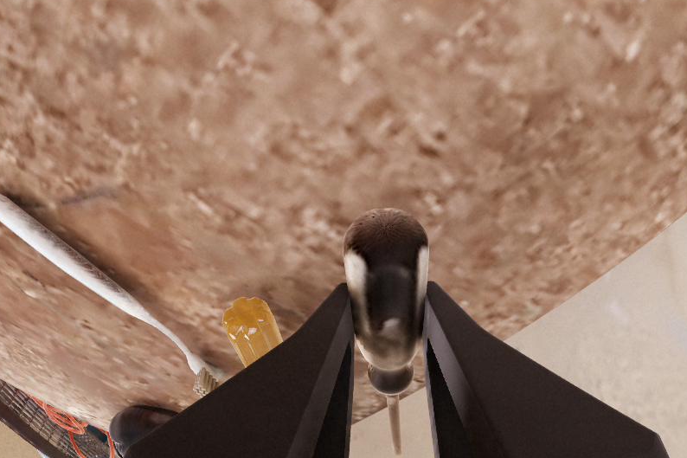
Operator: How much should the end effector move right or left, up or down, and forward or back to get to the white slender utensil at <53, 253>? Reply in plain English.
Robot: To get to the white slender utensil at <53, 253>: 0.114 m left, 0.002 m up and 0.016 m forward.
